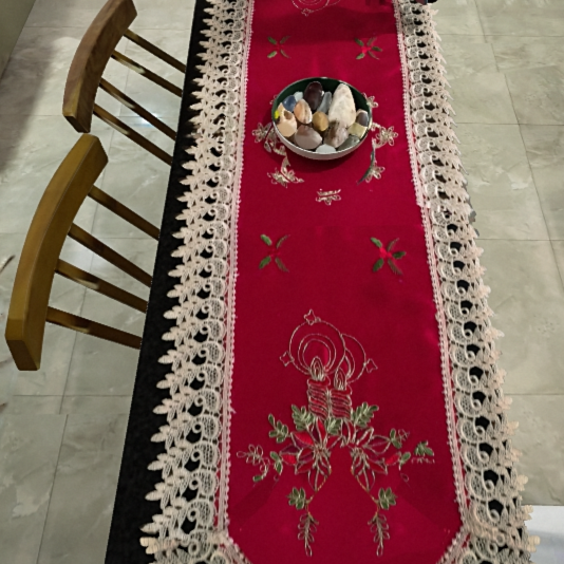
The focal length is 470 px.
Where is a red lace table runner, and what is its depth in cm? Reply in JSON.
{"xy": [349, 431], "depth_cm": 50.8}
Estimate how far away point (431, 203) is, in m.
0.64
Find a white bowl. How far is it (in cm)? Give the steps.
Pixel: (290, 89)
Edge pixels: (271, 118), (371, 118)
Apparent size = 371 − 271 = 100 px
Real size ≈ 14.4 cm
Depth = focal length × real size / apparent size = 470 × 14.4 / 100 = 67.7 cm
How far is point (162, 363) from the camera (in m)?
0.54
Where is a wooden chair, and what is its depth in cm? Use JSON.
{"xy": [55, 206], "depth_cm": 79.0}
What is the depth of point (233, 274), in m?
0.59
